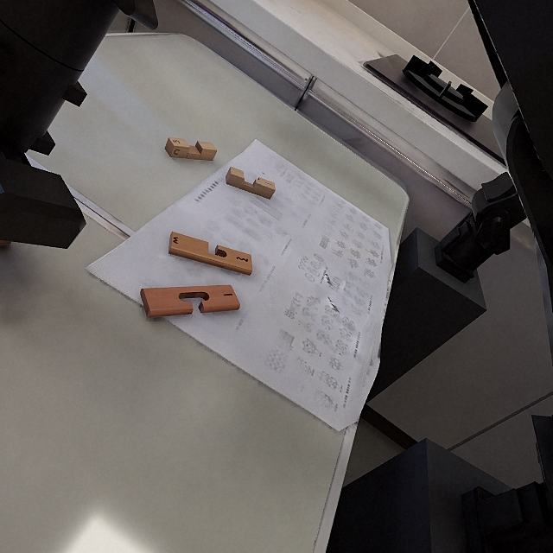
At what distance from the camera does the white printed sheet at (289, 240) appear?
approx. 20.8 inches

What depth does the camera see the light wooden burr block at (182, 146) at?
approx. 20.7 inches

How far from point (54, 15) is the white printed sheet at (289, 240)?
approx. 13.8 inches

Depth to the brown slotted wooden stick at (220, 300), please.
approx. 15.2 inches

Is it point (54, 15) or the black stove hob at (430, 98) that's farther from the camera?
the black stove hob at (430, 98)

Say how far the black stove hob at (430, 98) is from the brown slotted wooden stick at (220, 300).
approx. 31.1 inches

